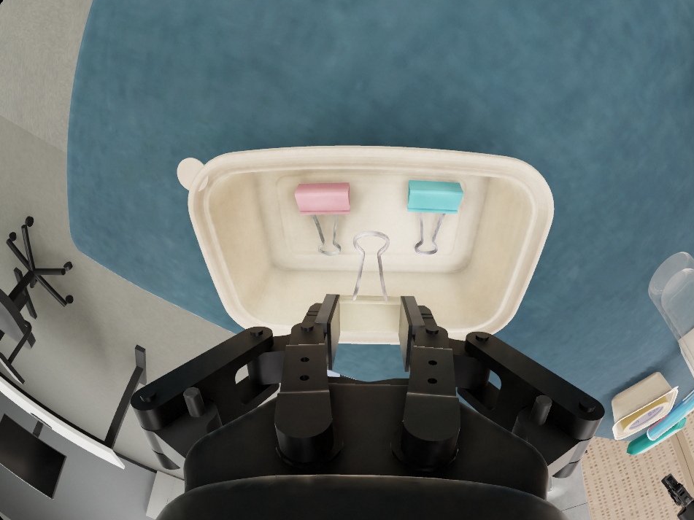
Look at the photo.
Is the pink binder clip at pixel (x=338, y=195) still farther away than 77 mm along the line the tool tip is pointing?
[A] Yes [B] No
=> B
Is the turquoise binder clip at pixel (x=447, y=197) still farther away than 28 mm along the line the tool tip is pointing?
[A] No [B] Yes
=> B
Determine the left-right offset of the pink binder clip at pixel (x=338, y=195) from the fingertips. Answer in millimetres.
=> 18 mm left
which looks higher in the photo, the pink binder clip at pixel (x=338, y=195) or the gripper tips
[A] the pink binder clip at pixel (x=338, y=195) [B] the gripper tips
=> A
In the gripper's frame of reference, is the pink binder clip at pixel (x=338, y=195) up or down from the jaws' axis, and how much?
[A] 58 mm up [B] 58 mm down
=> A
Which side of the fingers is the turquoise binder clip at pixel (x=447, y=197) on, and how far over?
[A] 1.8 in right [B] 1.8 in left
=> A
